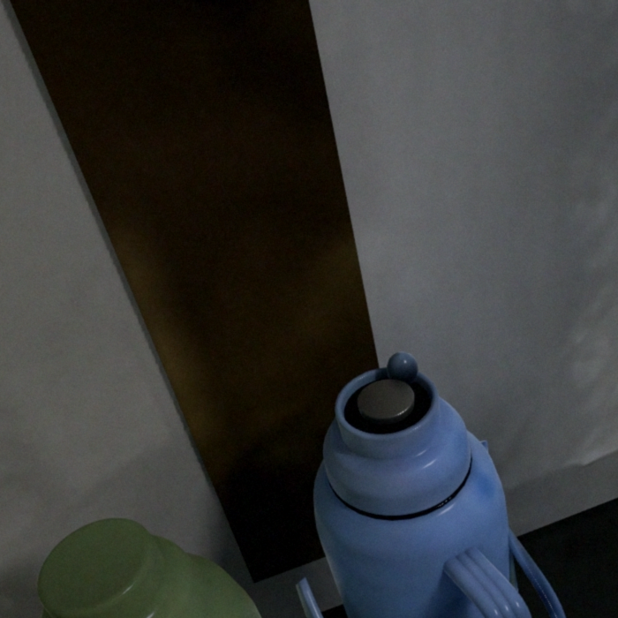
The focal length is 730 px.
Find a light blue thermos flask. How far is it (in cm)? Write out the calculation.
Position in the image: (455, 598)
Endpoints: (298, 594), (505, 501)
Apparent span = √((505 − 298)² + (594 − 501)²) = 227 px
Real span ≈ 16.8 cm
Distance from the camera = focal length × real span ÷ apparent span = 730 × 16.8 ÷ 227 = 54.0 cm
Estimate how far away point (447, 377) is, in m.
0.698
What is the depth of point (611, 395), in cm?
78.7
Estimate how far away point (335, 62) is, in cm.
50.8
